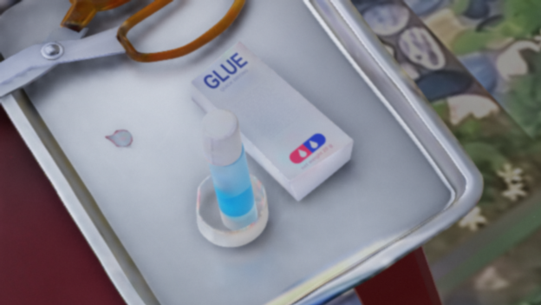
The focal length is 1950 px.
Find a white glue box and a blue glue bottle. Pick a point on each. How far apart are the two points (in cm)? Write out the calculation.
White glue box: at (309, 138), depth ≈ 117.4 cm
Blue glue bottle: at (236, 178), depth ≈ 111.6 cm
Difference in the image plane ≈ 4.9 cm
Depth difference = 117.4 - 111.6 = 5.8 cm
Straight-line distance = √(difference in the image plane² + depth difference²) = √(4.9² + 5.8²) = 7.6 cm
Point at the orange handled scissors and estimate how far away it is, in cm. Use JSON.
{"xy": [91, 47], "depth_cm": 122.0}
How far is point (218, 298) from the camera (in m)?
1.152
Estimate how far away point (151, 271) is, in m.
1.163
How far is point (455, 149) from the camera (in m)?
1.172
